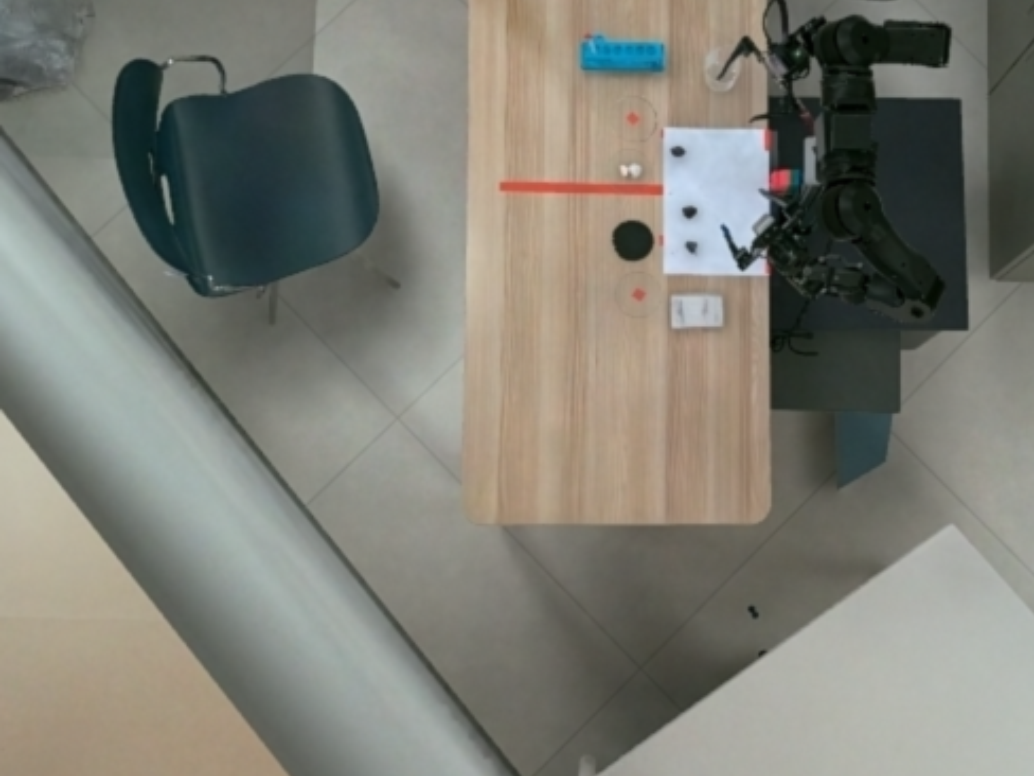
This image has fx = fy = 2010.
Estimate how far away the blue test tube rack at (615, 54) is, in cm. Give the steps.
Actual size ≈ 17.0 cm
Opposite edges: (580, 51), (665, 54)
Size in pixels = √((665 − 580)² + (54 − 51)²) = 85 px
Depth = focal length × actual size ÷ size in pixels = 2010 × 17.0 ÷ 85 = 402.0 cm
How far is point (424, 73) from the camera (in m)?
4.779
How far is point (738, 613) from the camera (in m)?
4.609
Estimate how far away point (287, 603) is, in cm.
282.3
